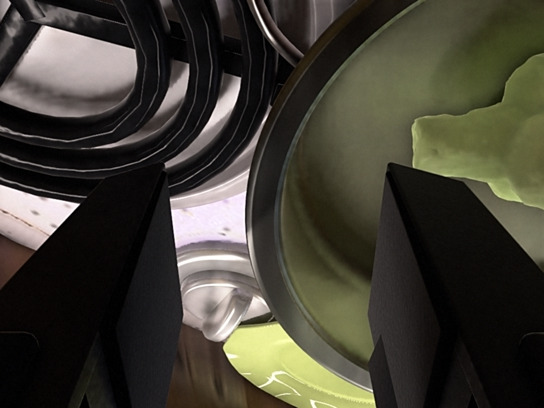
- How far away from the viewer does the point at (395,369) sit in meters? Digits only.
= 0.069
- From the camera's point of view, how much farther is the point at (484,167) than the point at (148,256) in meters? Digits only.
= 0.025
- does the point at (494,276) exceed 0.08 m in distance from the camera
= No.
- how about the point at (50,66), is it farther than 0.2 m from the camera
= No.
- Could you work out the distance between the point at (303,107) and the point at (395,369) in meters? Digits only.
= 0.038
